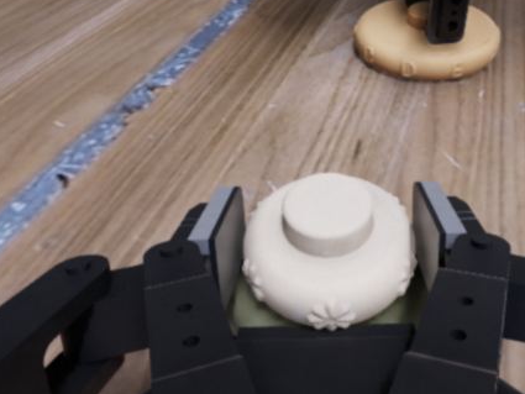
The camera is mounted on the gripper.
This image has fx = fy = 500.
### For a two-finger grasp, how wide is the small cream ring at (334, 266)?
Around 4.9 centimetres across.

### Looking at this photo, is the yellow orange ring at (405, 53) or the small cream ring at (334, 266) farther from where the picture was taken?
Probably the yellow orange ring.

